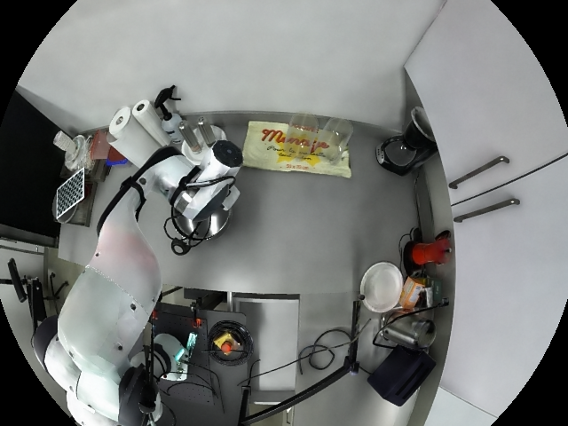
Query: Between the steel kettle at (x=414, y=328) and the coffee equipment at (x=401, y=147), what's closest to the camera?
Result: the steel kettle
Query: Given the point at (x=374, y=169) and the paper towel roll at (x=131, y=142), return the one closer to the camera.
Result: the paper towel roll at (x=131, y=142)
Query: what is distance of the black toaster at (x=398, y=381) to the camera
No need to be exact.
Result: 55 cm
